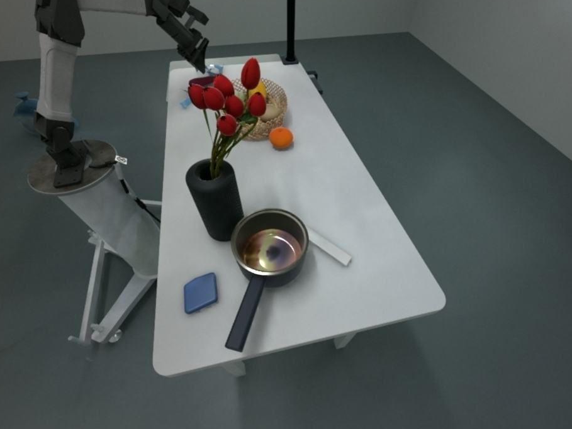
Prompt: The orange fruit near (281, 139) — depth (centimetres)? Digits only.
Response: 83.3

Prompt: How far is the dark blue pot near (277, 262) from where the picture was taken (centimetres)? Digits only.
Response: 61.5

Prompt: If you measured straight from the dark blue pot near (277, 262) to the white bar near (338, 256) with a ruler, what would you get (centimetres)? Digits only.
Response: 14.5

